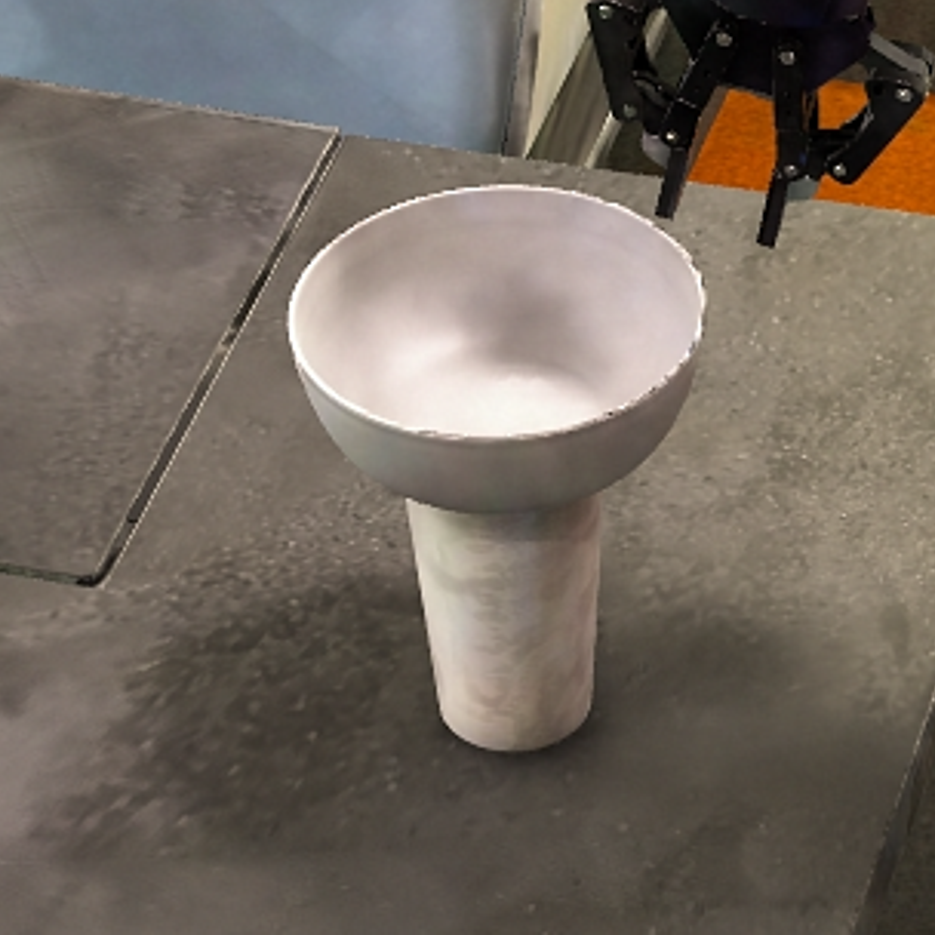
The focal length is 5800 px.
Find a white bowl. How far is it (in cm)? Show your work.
Pixel: (564, 398)
Edge pixels: (292, 350), (700, 350)
Size in pixels = 700 - 292 = 408 px
Physical size: about 17.1 cm
Depth = focal length * physical size / size in pixels = 5800 * 17.1 / 408 = 243.1 cm
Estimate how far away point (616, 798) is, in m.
2.45
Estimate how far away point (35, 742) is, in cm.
248.2
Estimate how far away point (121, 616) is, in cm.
254.8
